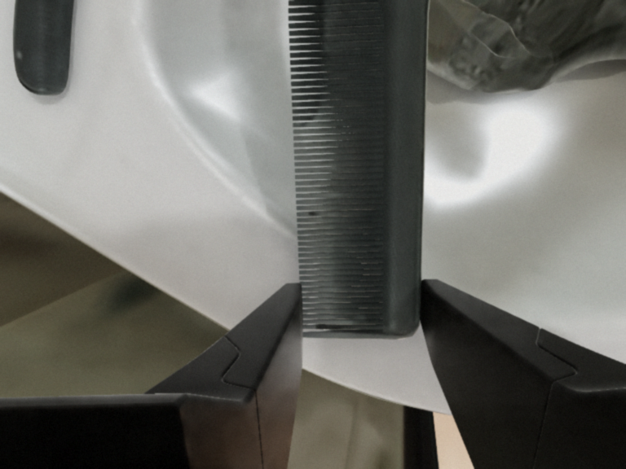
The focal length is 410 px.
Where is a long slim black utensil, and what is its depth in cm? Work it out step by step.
Location: (39, 68)
Endpoints: (13, 48), (70, 48)
Size in the image = 70 - 13 = 57 px
True size ≈ 1.7 cm
Depth = focal length · true size / size in the image = 410 · 1.7 / 57 = 12.2 cm
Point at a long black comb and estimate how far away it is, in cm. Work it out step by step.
Location: (388, 232)
Endpoints: (295, 169), (424, 169)
Size in the image = 424 - 295 = 129 px
True size ≈ 3.1 cm
Depth = focal length · true size / size in the image = 410 · 3.1 / 129 = 9.9 cm
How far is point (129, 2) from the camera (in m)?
0.122
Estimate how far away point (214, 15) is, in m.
0.160
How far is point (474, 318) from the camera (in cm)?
7.8
